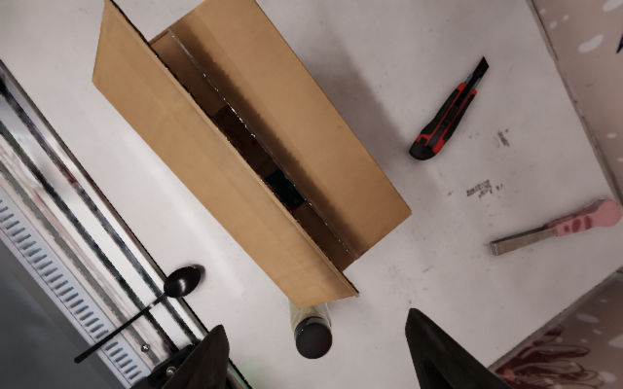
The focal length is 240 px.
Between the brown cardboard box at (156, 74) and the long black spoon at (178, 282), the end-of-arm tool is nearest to the brown cardboard box.
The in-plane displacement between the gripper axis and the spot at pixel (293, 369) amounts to 0.9 inches left and 12.4 inches down.
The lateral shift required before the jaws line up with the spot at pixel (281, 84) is 0.7 inches left.
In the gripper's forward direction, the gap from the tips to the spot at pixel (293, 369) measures 6.6 inches.
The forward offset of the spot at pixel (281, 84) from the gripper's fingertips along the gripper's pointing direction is 5.6 inches.
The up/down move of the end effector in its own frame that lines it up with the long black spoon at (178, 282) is 6.5 inches down.
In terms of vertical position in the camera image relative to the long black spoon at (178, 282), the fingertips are further down.
